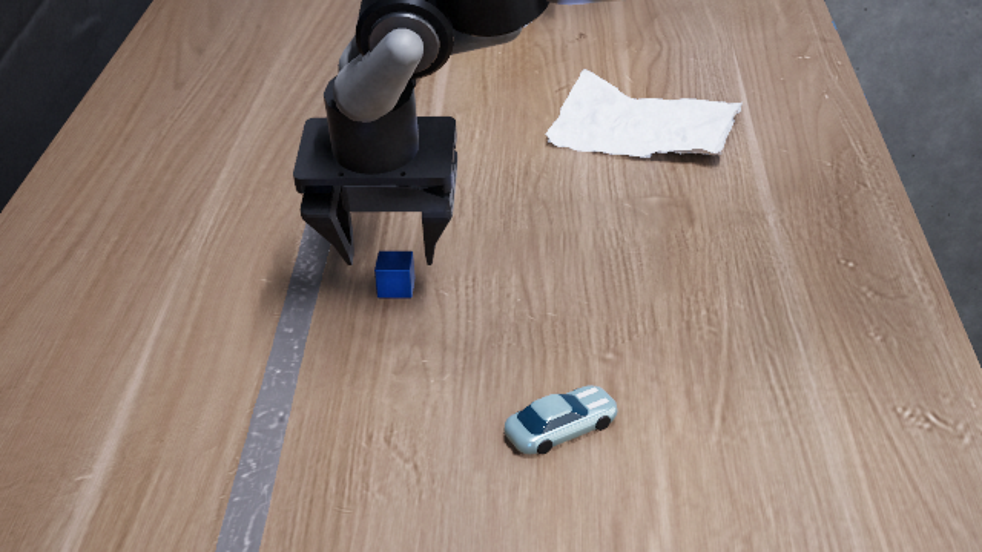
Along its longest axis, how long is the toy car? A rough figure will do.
7 cm.
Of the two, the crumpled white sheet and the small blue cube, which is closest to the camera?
The small blue cube.
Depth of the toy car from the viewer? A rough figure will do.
75 cm.
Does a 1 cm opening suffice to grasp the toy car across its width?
No.
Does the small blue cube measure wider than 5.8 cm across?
No.
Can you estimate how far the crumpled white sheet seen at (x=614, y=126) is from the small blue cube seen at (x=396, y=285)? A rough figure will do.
31 cm.
